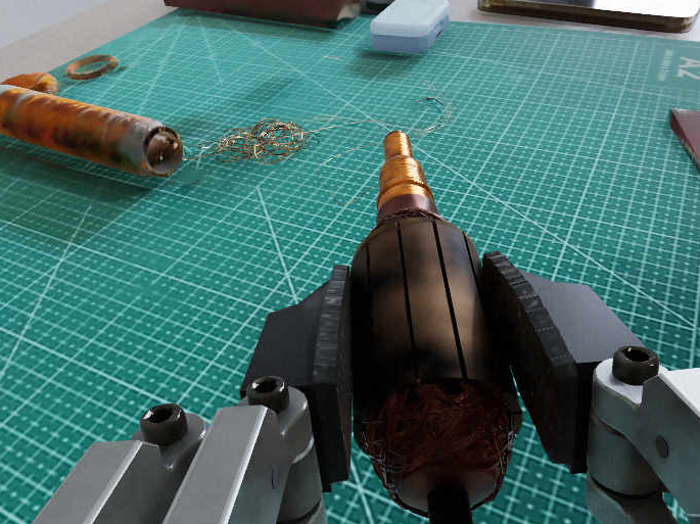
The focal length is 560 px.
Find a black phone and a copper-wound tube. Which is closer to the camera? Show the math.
Black phone: pixel (622, 1), depth ≈ 40.8 cm
Copper-wound tube: pixel (8, 109), depth ≈ 31.4 cm
Comparison: 31.4 < 40.8
Answer: copper-wound tube
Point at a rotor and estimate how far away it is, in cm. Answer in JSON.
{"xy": [454, 419], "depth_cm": 9.4}
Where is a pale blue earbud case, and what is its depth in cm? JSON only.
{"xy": [387, 31], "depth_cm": 38.5}
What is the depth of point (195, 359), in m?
0.201
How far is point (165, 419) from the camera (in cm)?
7.1
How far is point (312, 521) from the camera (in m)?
0.078
